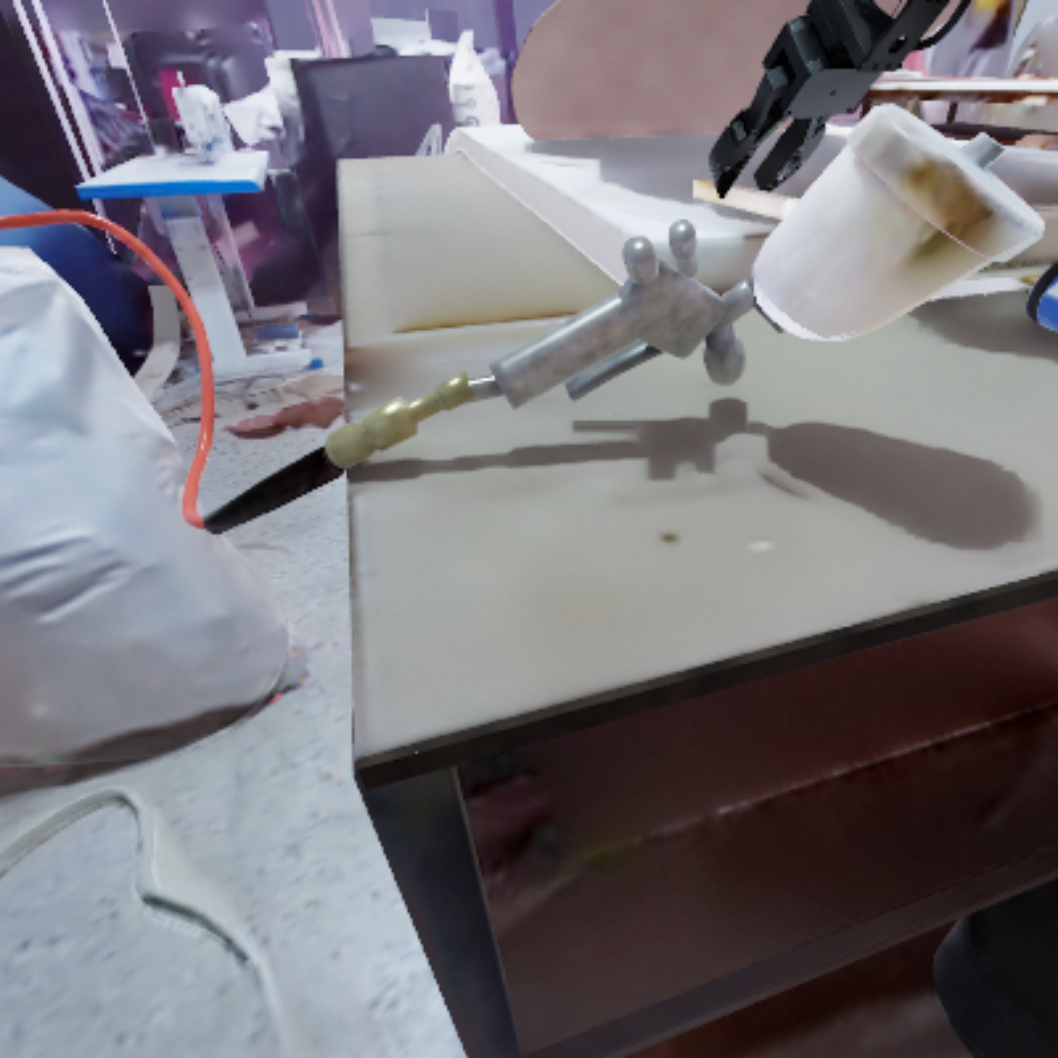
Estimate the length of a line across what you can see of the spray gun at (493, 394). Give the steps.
Physical size ≈ 37.8 cm
Edges: (201, 518), (918, 214)
Size in the image = √((918 − 201)² + (518 − 214)²) = 779 px
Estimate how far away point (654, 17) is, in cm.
99.6
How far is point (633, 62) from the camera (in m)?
1.113
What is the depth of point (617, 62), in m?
1.106
